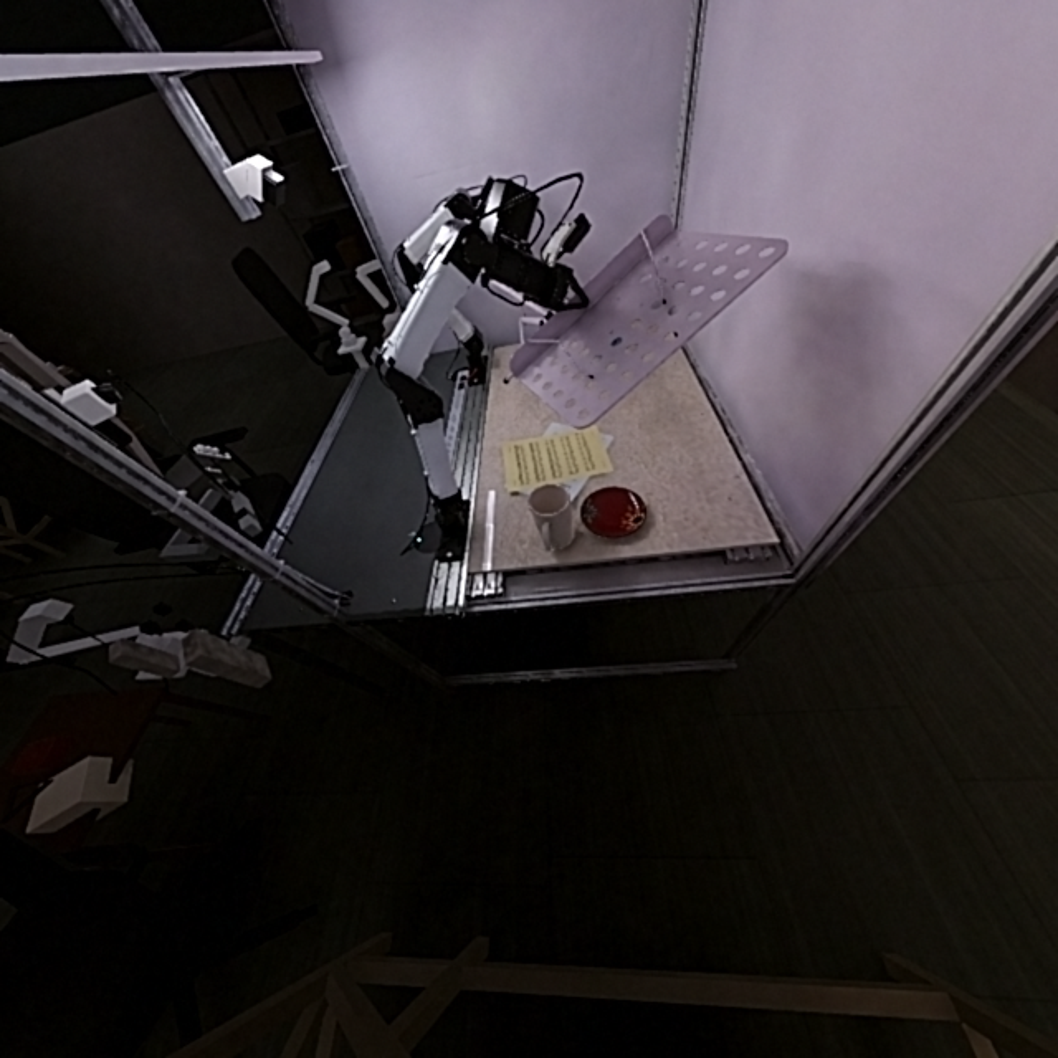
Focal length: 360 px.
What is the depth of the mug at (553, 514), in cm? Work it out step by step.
Physical span ≈ 15.4 cm
Opposite edges: (543, 484), (564, 546)
Span in the image = sqrt((564 - 543)^2 + (546 - 484)^2) = 65 px
Distance = focal length * physical span / span in the image = 360 * 15.4 / 65 = 85.3 cm
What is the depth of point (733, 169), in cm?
86.2
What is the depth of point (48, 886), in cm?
69.2
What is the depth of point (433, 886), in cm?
111.8
